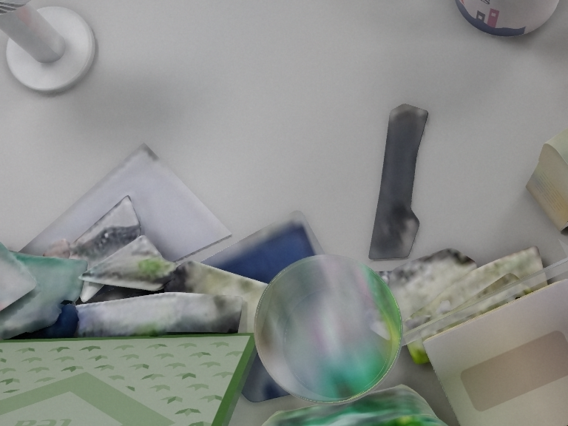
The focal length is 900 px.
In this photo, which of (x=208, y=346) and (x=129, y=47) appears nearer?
(x=208, y=346)

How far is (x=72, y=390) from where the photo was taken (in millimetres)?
550

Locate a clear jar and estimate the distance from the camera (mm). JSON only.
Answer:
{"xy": [305, 348], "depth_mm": 541}

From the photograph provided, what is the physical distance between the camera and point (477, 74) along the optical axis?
2.239 feet

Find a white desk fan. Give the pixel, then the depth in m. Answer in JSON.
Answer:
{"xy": [34, 39], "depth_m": 0.673}

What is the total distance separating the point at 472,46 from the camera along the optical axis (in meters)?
0.688

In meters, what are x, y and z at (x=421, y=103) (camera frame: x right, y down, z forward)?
(0.104, -0.083, 0.683)

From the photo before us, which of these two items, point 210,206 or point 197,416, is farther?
point 210,206

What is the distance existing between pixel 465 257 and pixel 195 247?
199mm

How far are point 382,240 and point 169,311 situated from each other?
162 mm

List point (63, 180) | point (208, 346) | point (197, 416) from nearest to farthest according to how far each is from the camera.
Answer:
point (197, 416) < point (208, 346) < point (63, 180)

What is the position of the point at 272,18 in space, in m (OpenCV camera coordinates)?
(-0.009, -0.154, 0.712)

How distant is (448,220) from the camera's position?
0.660 metres

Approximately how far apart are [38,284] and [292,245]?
7.43 inches

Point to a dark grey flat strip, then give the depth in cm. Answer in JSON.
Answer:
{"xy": [390, 237], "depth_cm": 66.0}

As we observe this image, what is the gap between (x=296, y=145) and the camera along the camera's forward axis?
687 mm

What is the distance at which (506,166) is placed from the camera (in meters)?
0.664

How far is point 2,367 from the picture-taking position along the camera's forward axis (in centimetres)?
59.4

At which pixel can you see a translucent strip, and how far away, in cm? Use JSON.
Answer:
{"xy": [451, 308], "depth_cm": 59.8}

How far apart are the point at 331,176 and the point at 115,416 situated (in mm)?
258

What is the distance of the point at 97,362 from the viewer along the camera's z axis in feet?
1.946
